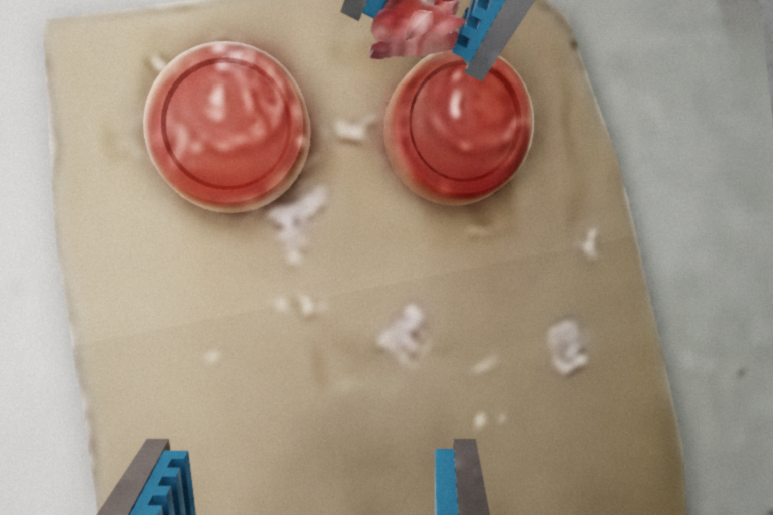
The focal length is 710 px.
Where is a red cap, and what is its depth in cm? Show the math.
Position in the image: (202, 121)
Edge pixels: (199, 45), (253, 209)
Size in pixels = sqrt((253 - 199)^2 + (209 - 45)^2) = 173 px
Actual size: about 4.2 cm
Distance = focal length * actual size / size in pixels = 710 * 4.2 / 173 = 17.2 cm
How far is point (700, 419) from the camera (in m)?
0.20
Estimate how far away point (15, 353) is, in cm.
17.0
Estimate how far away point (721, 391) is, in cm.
20.8
